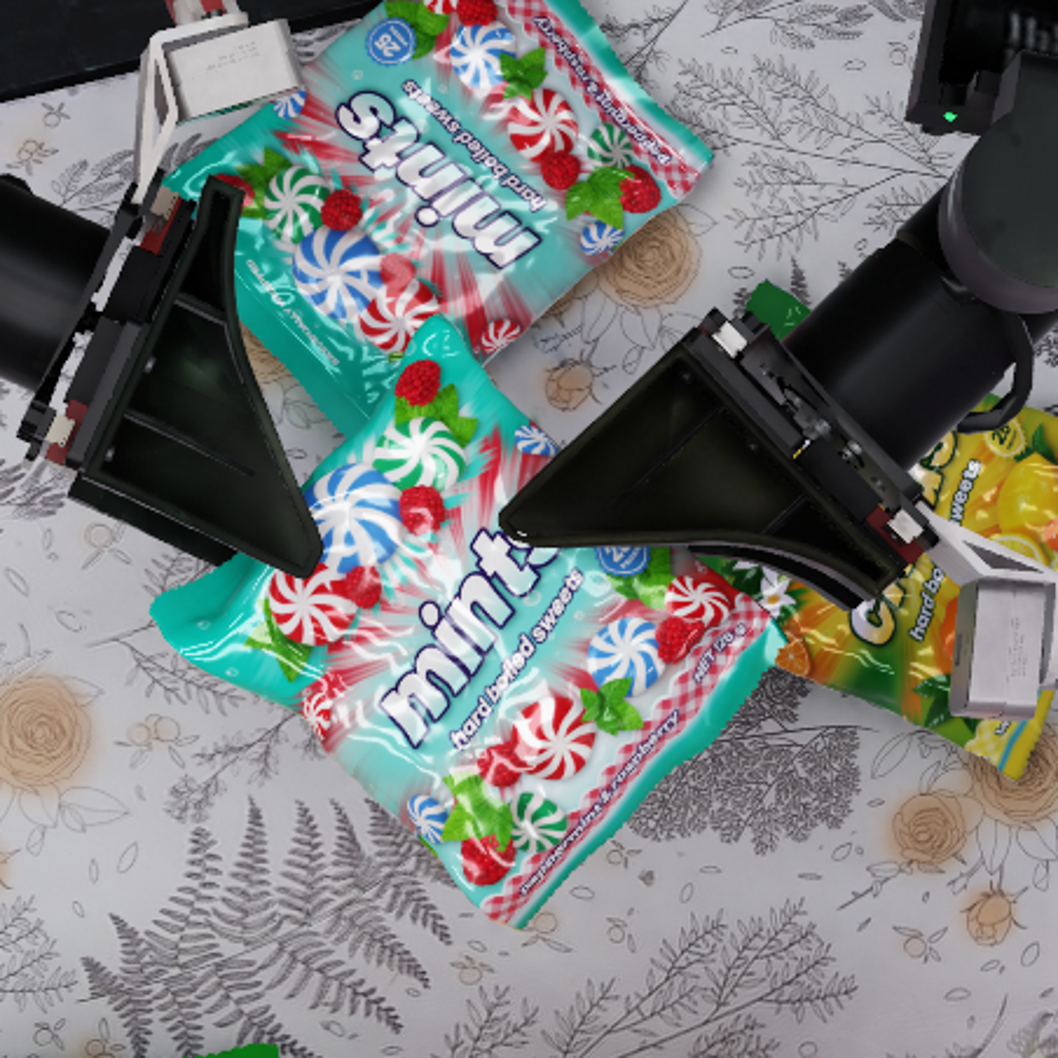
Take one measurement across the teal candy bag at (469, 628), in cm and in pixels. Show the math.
Physical span ≈ 14.7 cm
Edges: (306, 479), (650, 792)
Apparent span = √((650 − 306)² + (792 − 479)²) = 465 px
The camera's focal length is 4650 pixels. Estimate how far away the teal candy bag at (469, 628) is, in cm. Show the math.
Depth = focal length × physical span ÷ apparent span = 4650 × 14.7 ÷ 465 = 147.0 cm
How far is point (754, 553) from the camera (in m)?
1.48
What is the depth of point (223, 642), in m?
1.45
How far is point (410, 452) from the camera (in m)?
1.45
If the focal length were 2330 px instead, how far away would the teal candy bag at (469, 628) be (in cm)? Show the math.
Depth = focal length × physical span ÷ apparent span = 2330 × 14.7 ÷ 465 = 73.7 cm
